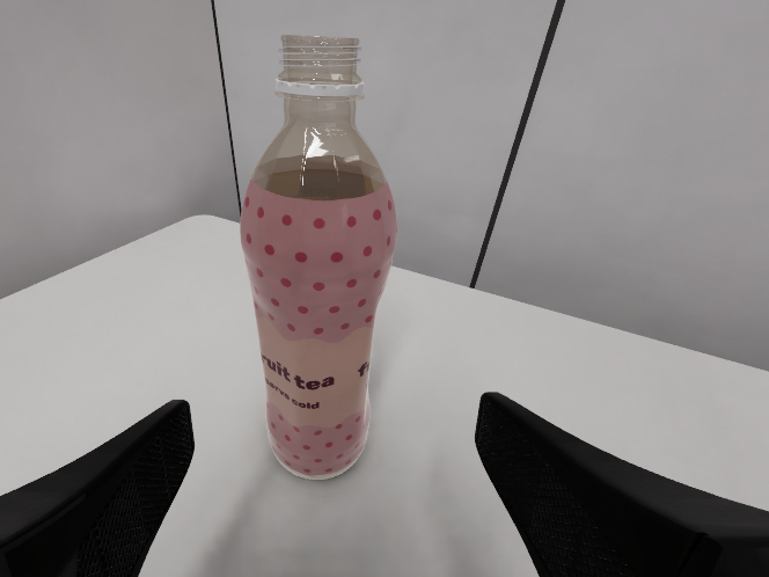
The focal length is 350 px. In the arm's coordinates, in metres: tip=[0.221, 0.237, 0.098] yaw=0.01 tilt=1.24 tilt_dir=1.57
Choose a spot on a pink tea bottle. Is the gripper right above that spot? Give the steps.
Pink tea bottle: pixel (342, 211)
Going straight down, the gripper lands at: (328, 547)
Gap right in the picture ≈ 0.000 m
Gap up in the picture ≈ 0.038 m
Picture right, in the arm's axes = (cos(yaw), sin(yaw)) = (cos(0.01), sin(0.01)) = (1.000, 0.010)
Picture up, in the arm's axes = (-sin(yaw), cos(yaw)) = (-0.010, 1.000)
Move = gap right × picture right + gap up × picture up = 0.000 × (1.000, 0.010) + 0.038 × (-0.010, 1.000) = (0.000, 0.038) m
Goal = tip + move = (0.221, 0.237) + (0.000, 0.038) = (0.221, 0.275) m
Distance to move = √(0.000² + 0.038²) = 0.038 m
Lined up (within 0.02 m)? 0.038 ≥ 0.02, so no
